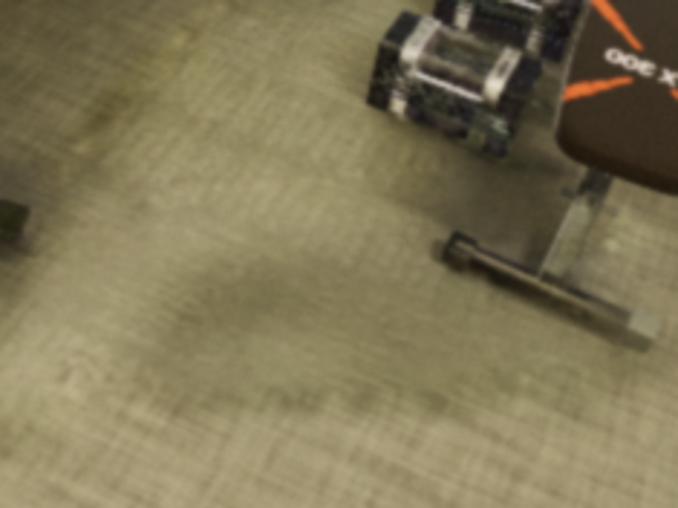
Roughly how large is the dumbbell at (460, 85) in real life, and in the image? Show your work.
Physical span ≈ 31.2 cm
Endpoints: (378, 53), (527, 112)
Span in the image = √((527 - 378)² + (112 - 53)²) = 160 px
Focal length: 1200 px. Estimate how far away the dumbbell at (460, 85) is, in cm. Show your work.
Distance = focal length × physical span / span in the image = 1200 × 31.2 / 160 = 234.0 cm
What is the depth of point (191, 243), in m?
2.080
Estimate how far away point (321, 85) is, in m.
2.454
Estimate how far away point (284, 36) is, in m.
2.563
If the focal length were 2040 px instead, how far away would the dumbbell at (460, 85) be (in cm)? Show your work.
Distance = focal length × physical span / span in the image = 2040 × 31.2 / 160 = 397.8 cm
